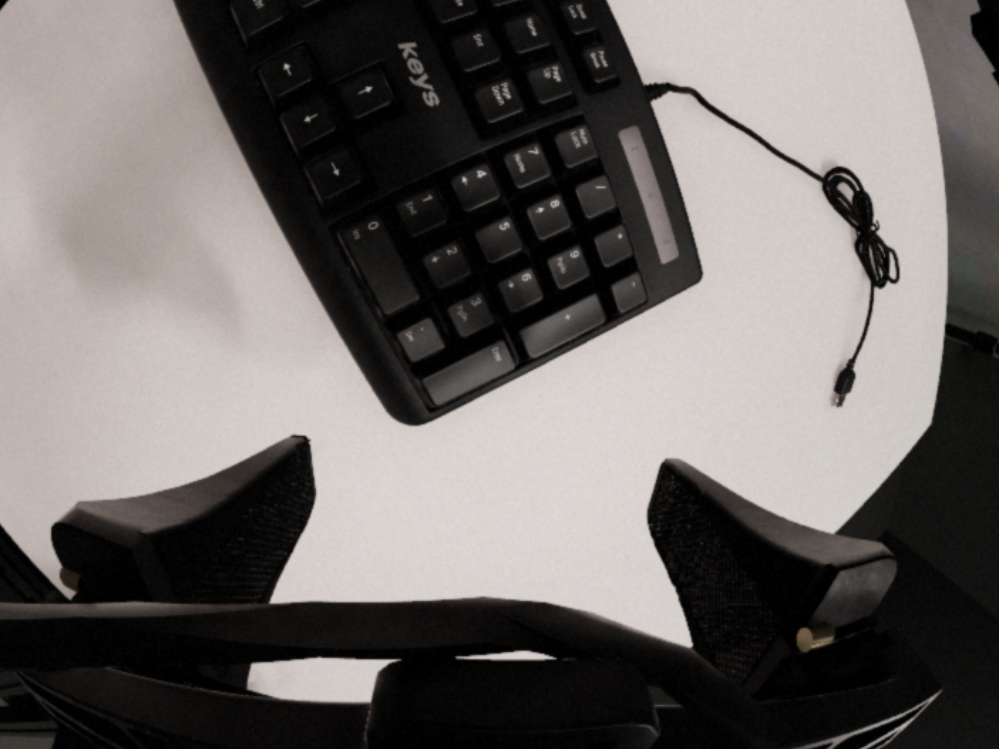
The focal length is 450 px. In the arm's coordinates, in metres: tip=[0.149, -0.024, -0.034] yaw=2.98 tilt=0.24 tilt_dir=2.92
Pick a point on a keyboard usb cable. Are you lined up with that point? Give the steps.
Keyboard usb cable: at (846, 383)
Going straight down, the gripper lands at: (452, 406)
Offset right in the image ≈ 0.283 m
Offset up in the image ≈ -0.009 m, ignoring height (the point only appears above the landing spot because of the viewpoint)
Image right, in the arm's axes = (cos(yaw), sin(yaw)) = (cos(2.98), sin(2.98)) = (-0.987, 0.161)
Image up, in the arm's axes = (-sin(yaw), cos(yaw)) = (-0.161, -0.987)
Move = offset right · image right + offset up · image up = 0.283 · (-0.987, 0.161) + (-0.009) · (-0.161, -0.987) = (-0.278, 0.054) m
Goal = tip + move = (0.149, -0.024) + (-0.278, 0.054) = (-0.129, 0.030) m
Distance to move = √((-0.278)² + 0.054²) = 0.283 m
Lined up (within 0.02 m)? 0.283 ≥ 0.02, so no
